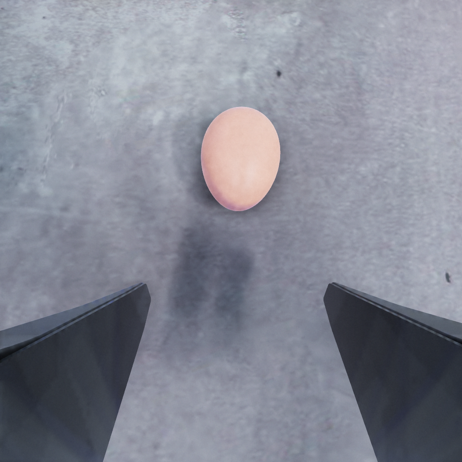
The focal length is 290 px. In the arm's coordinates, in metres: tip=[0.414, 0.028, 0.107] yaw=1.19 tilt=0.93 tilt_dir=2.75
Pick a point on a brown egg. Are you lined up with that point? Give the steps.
Brown egg: at (251, 137)
Going straight down, the gripper lands at: (234, 289)
Error right in the image ≈ 0.008 m
Error up in the image ≈ 0.070 m
Image right, in the arm's axes = (cos(yaw), sin(yaw)) = (cos(1.19), sin(1.19)) = (0.372, 0.928)
Image up, in the arm's axes = (-sin(yaw), cos(yaw)) = (-0.928, 0.372)
Move = error right × image right + error up × image up = 0.008 × (0.372, 0.928) + 0.070 × (-0.928, 0.372) = (-0.062, 0.033) m
Goal = tip + move = (0.414, 0.028) + (-0.062, 0.033) = (0.352, 0.061) m
Distance to move = √((-0.062)² + 0.033²) = 0.070 m
Lined up (within 0.02 m)? 0.070 ≥ 0.02, so no
